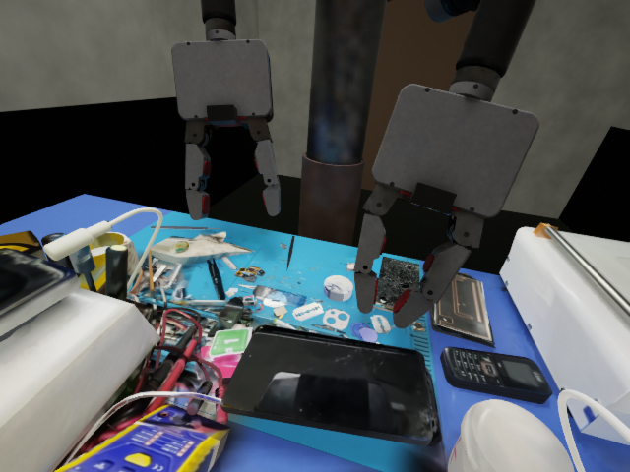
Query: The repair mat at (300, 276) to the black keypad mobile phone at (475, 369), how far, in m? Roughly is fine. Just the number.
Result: 0.27
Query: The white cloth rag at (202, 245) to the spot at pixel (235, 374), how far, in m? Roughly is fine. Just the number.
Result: 0.28
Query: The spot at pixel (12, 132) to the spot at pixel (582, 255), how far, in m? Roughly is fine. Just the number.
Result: 1.61
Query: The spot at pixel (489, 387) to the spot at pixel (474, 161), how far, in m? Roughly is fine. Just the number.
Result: 0.25
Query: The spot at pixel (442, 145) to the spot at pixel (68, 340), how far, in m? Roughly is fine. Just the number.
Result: 0.38
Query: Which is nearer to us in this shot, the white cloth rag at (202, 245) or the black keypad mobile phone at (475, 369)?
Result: black keypad mobile phone
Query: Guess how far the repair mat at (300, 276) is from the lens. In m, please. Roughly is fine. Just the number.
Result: 0.48
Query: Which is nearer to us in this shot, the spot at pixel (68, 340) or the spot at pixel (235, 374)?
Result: spot at pixel (68, 340)
